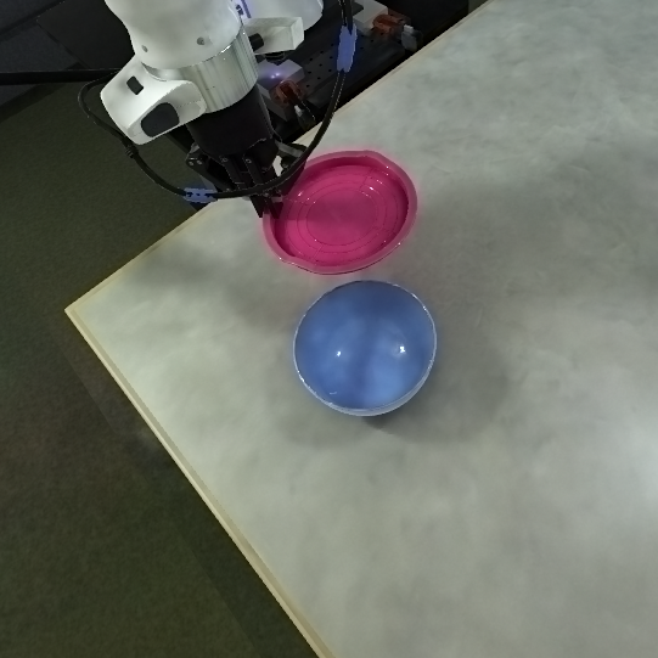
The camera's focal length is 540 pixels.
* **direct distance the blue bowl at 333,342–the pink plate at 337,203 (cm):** 16.1
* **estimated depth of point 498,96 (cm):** 78.4
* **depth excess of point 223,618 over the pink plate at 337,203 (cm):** 63.1
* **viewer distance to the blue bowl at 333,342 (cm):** 62.6
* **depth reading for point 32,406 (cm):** 159.9
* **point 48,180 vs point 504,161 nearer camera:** point 504,161
